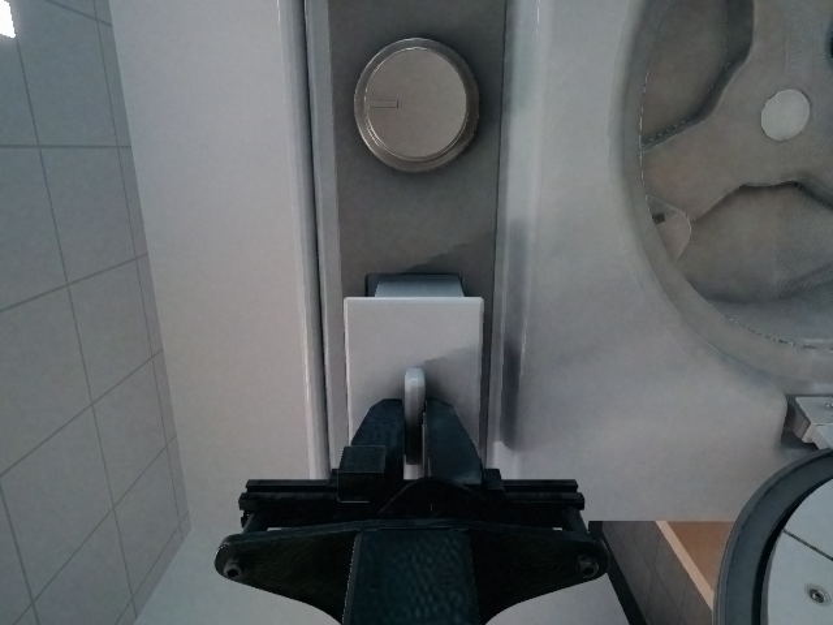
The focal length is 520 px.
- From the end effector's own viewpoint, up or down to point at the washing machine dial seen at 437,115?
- Up
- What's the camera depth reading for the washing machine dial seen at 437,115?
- 193 millimetres
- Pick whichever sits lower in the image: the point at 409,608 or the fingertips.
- The point at 409,608
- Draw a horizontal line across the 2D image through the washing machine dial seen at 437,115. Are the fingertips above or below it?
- Below
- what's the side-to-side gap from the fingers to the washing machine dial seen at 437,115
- 9 millimetres to the right
